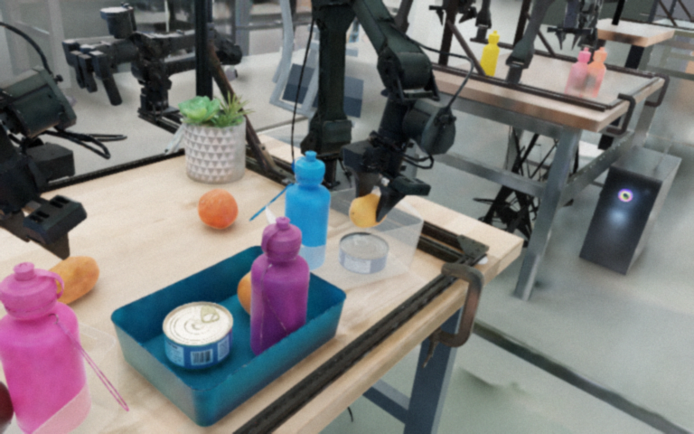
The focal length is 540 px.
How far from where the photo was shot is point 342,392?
2.197 ft

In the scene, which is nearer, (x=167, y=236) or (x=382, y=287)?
(x=382, y=287)

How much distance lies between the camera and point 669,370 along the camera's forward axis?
6.655 feet

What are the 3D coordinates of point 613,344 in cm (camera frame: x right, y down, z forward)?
(105.4, 50.6, 213.1)

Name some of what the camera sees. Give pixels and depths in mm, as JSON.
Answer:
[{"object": "blue tuna can", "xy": [204, 338], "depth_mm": 669}, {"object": "pink water bottle", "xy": [49, 331], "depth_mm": 516}, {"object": "yellow mango toy", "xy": [358, 215], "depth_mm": 904}, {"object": "computer", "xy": [628, 179], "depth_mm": 2460}, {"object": "purple bottle", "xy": [272, 315], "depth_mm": 656}, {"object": "green succulent plant", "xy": [203, 117], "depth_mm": 1131}]

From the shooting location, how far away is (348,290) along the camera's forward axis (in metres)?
0.860

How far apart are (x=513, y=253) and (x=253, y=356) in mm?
572

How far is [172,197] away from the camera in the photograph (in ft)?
3.562

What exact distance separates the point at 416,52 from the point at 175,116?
839mm

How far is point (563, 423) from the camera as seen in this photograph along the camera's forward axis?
174.9cm

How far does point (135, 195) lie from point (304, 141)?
35.4 centimetres

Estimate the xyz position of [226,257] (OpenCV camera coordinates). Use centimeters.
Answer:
(-20.5, 6.8, 91.2)

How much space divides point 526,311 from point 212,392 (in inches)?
76.27

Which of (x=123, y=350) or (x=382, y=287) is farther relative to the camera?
(x=382, y=287)

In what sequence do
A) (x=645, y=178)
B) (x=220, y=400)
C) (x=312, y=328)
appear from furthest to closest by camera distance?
(x=645, y=178)
(x=312, y=328)
(x=220, y=400)

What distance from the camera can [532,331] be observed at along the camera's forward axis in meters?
2.159

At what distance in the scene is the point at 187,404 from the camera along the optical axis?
1.945 feet

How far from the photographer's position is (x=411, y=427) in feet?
4.322
